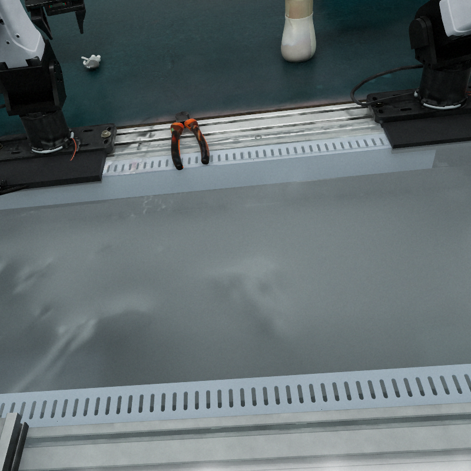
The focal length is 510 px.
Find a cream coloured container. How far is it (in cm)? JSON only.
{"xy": [299, 26], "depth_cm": 87.0}
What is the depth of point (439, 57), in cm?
69.0
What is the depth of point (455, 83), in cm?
69.9
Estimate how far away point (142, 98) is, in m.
0.898
